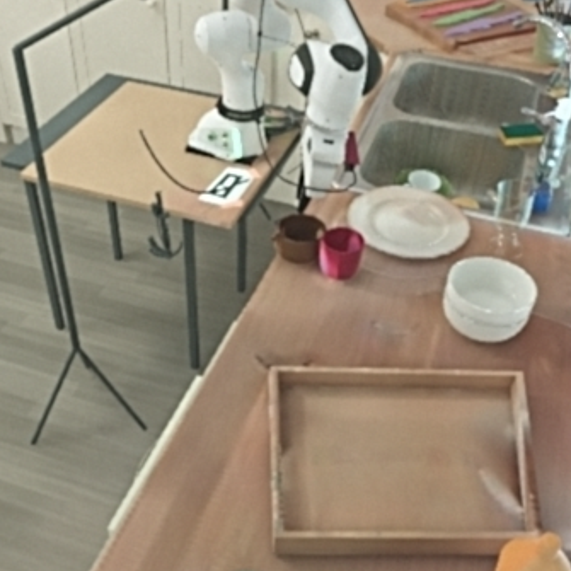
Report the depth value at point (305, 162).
4.9 ft
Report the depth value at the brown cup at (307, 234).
5.4 ft
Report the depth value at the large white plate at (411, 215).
5.6 ft
